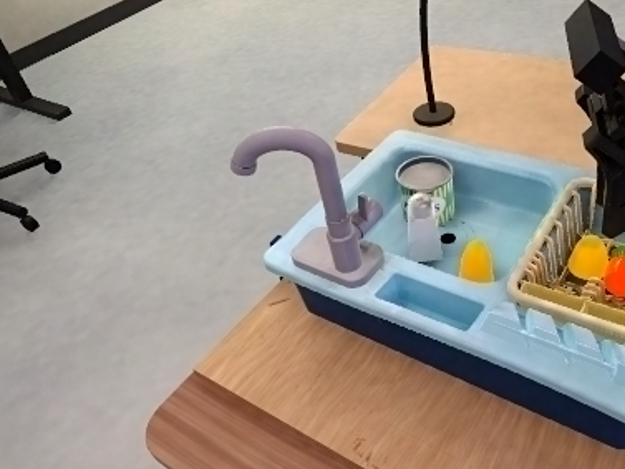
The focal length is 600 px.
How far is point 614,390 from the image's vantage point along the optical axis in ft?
1.385

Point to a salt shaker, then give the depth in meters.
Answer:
(420, 207), 0.598 meters

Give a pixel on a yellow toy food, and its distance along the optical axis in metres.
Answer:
[579,262], 0.557 metres

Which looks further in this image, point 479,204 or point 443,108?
point 443,108

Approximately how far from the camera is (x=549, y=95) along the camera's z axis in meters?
0.982

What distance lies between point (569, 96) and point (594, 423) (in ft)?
2.189

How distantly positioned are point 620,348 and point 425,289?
179 mm

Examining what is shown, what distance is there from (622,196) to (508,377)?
0.180 metres

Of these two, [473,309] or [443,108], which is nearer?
[473,309]

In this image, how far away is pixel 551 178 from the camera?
0.617 metres

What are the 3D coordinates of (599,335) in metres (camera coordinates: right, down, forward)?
(0.229, 0.081, 0.460)

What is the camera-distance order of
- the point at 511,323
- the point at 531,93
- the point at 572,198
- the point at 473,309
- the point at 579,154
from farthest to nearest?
1. the point at 531,93
2. the point at 579,154
3. the point at 572,198
4. the point at 473,309
5. the point at 511,323

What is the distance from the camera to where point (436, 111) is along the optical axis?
0.995m

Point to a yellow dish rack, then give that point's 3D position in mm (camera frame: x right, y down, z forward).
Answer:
(619, 319), at (254, 70, 474)

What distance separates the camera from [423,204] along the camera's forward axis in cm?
59.8

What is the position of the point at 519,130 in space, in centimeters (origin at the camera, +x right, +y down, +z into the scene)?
(33.1, -16.6, 92.3)

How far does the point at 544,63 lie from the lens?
1066 millimetres

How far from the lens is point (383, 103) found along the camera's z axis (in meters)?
1.071

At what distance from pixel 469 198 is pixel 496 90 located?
1.351 ft

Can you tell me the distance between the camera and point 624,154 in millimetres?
429

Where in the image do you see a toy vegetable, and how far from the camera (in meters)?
(622, 284), 0.525 meters
